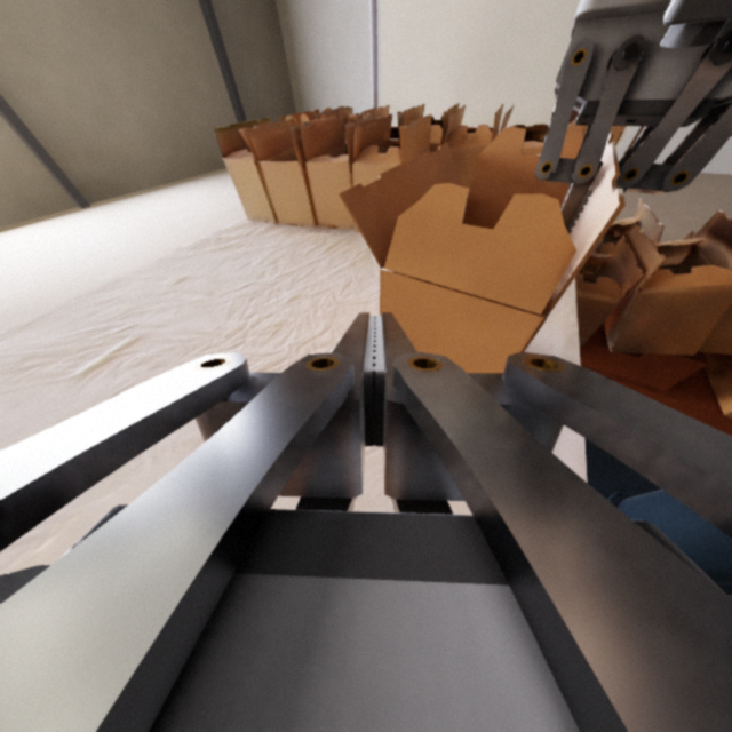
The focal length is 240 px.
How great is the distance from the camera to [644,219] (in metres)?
0.692

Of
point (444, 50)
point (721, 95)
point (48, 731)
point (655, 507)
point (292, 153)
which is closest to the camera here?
point (48, 731)

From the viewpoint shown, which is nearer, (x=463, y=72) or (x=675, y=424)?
(x=675, y=424)

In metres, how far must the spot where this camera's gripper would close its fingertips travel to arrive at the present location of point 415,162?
0.189

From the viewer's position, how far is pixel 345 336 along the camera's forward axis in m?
0.071

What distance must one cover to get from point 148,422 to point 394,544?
3.2 cm

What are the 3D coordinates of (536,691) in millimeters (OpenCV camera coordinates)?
(9, 18, 13)

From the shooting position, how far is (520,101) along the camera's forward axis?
0.718 metres

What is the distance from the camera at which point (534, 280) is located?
0.393 feet

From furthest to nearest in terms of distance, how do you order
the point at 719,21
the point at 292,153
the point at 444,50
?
the point at 444,50
the point at 292,153
the point at 719,21

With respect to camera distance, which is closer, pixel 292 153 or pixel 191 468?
pixel 191 468

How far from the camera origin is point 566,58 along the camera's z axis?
4.93 inches

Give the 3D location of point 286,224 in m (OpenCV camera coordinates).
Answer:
(-0.214, -0.380, 0.636)

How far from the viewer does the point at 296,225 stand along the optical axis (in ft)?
2.064

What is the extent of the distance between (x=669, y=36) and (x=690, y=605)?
19.9 cm

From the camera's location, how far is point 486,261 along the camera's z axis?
0.128m

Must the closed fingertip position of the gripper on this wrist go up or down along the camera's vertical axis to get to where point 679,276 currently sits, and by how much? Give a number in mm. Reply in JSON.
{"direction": "up", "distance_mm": 163}

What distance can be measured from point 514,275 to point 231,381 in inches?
5.49

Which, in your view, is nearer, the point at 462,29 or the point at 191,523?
the point at 191,523

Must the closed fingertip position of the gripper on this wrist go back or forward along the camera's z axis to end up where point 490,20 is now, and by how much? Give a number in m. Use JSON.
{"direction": "forward", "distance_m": 0.548}

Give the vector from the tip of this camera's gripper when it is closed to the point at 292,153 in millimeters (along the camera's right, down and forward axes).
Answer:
(-196, -541, 512)

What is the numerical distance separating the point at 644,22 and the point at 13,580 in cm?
25.4

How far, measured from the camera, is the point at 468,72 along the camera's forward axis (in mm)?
734

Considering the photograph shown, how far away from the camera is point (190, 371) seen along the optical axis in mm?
40

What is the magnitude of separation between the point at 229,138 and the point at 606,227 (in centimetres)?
80.4

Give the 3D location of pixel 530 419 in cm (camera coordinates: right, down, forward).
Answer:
(2.7, 0.9, 3.9)
